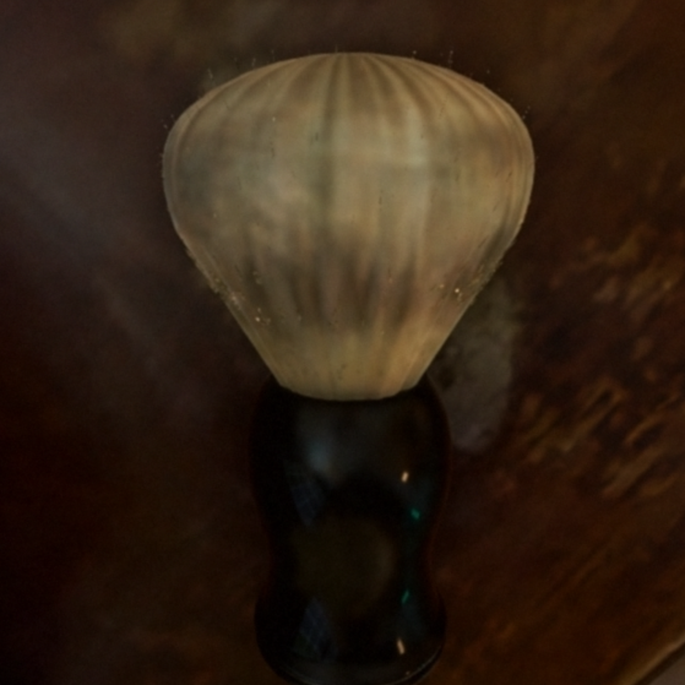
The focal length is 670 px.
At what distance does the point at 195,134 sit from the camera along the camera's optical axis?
0.086 m

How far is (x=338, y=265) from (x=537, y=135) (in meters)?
0.066

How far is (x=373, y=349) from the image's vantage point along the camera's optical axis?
96mm

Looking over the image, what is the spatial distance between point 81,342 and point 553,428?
10.0 cm

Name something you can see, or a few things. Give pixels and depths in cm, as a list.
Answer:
- brush [419, 183]: 7.9 cm

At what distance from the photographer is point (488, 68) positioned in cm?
12.5

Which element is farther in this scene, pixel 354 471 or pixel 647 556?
pixel 647 556

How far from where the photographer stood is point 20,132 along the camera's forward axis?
12.5 cm

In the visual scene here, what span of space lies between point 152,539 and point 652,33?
5.67 inches

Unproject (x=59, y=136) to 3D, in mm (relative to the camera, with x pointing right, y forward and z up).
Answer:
(-55, 126, 40)

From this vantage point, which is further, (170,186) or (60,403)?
(60,403)

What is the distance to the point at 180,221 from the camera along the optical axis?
0.093m

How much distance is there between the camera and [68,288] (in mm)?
133

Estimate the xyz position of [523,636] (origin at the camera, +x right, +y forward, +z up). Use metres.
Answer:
(0.040, 0.156, -0.065)

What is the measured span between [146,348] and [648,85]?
0.112m

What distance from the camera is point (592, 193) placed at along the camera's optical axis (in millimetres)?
131

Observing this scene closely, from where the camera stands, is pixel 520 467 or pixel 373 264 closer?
pixel 373 264

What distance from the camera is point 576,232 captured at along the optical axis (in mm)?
133
